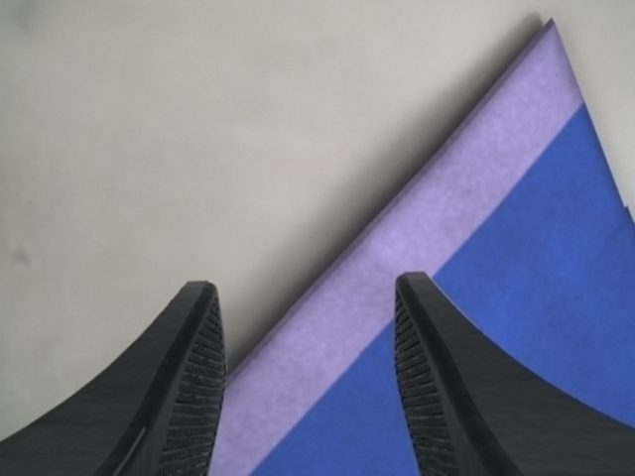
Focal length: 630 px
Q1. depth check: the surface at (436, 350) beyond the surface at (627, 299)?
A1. no

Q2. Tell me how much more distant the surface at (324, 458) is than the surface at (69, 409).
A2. around 12.3 centimeters

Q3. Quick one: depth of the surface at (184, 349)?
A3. around 9.9 centimeters

